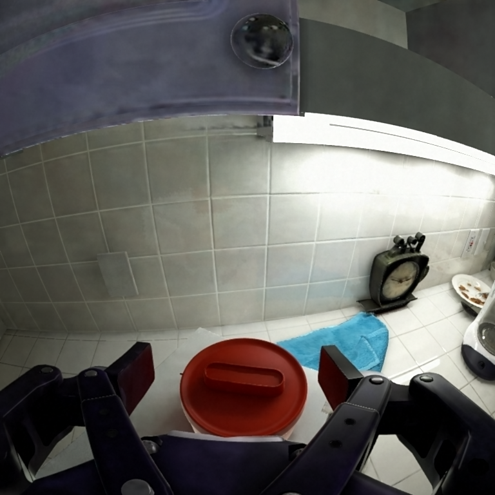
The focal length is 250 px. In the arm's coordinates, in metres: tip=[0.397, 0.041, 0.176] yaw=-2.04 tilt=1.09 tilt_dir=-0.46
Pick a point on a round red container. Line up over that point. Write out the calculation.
Round red container: at (250, 386)
Where the gripper would land: (241, 423)
Gap right in the image ≈ 0.008 m
Gap up in the image ≈ 0.031 m
Image right, in the arm's axes = (cos(yaw), sin(yaw)) = (cos(-2.04), sin(-2.04)) = (-0.452, -0.892)
Image up, in the arm's axes = (-sin(yaw), cos(yaw)) = (0.892, -0.452)
Move = gap right · image right + gap up · image up = 0.008 · (-0.452, -0.892) + 0.031 · (0.892, -0.452) = (0.024, -0.021) m
Target = tip + move = (0.397, 0.041) + (0.024, -0.021) = (0.421, 0.020) m
Distance to move = √(0.024² + (-0.021)²) = 0.032 m
Already lined up (within 0.02 m)? 0.032 ≥ 0.02, so no
